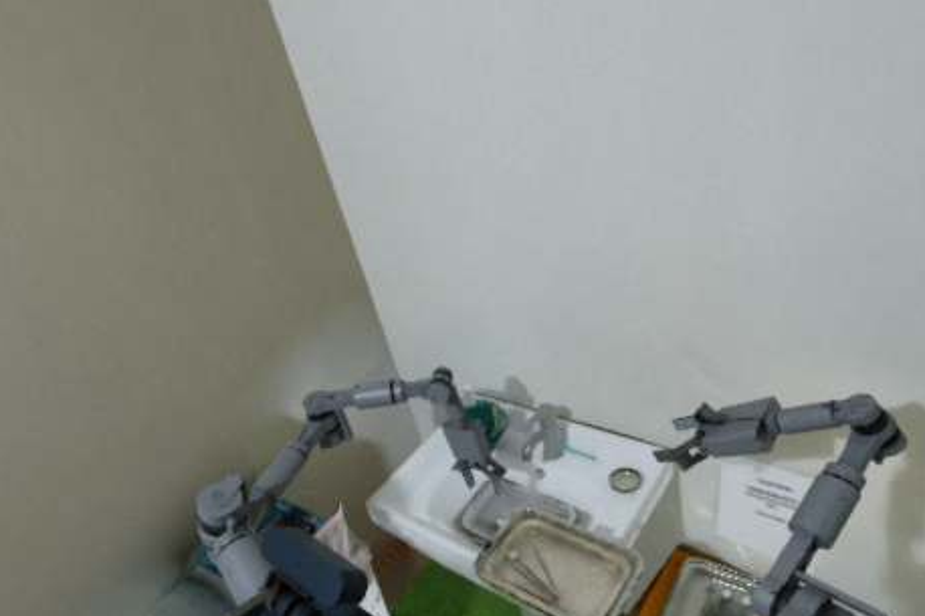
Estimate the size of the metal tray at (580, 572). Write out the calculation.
Actual size: about 25.7 cm
Opposite edges: (502, 543), (614, 599)
Size in the image = sqrt((614 - 502)^2 + (599 - 543)^2) = 125 px
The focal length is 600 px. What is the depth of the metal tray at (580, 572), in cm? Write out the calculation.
Depth = focal length * actual size / size in the image = 600 * 25.7 / 125 = 123.4 cm
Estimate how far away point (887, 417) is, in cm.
82.6
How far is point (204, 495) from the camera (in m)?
1.018
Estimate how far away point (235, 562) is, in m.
0.976
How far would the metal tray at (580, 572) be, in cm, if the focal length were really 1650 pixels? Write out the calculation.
Depth = focal length * actual size / size in the image = 1650 * 25.7 / 125 = 339.2 cm
